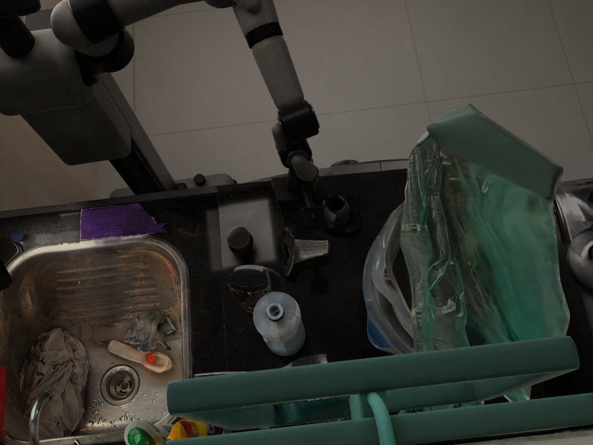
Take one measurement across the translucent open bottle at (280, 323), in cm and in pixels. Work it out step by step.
True size ≈ 8.1 cm
Opposite edges: (257, 329), (301, 319)
Apparent size = √((301 − 257)² + (329 − 319)²) = 45 px
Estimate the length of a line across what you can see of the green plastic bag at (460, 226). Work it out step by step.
True size ≈ 23.3 cm
Opposite edges: (400, 229), (554, 222)
Apparent size = √((554 − 400)² + (229 − 222)²) = 154 px
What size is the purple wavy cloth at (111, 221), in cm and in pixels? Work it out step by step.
True size ≈ 17.6 cm
Opposite edges: (80, 225), (153, 217)
Apparent size = √((153 − 80)² + (225 − 217)²) = 73 px
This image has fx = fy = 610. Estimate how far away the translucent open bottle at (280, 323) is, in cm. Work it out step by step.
Depth = focal length × true size / apparent size = 610 × 8.1 / 45 = 109.8 cm
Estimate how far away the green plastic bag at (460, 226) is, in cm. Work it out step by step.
Depth = focal length × true size / apparent size = 610 × 23.3 / 154 = 92.3 cm
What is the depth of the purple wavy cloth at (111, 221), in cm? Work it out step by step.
Depth = focal length × true size / apparent size = 610 × 17.6 / 73 = 147.1 cm
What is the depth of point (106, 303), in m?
1.514
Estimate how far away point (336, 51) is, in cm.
269.4
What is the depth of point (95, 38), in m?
1.063
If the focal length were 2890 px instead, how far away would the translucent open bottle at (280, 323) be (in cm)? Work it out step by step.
Depth = focal length × true size / apparent size = 2890 × 8.1 / 45 = 520.2 cm
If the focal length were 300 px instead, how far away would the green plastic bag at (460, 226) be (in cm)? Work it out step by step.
Depth = focal length × true size / apparent size = 300 × 23.3 / 154 = 45.4 cm
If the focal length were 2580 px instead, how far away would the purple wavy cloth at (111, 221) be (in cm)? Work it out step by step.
Depth = focal length × true size / apparent size = 2580 × 17.6 / 73 = 622.0 cm
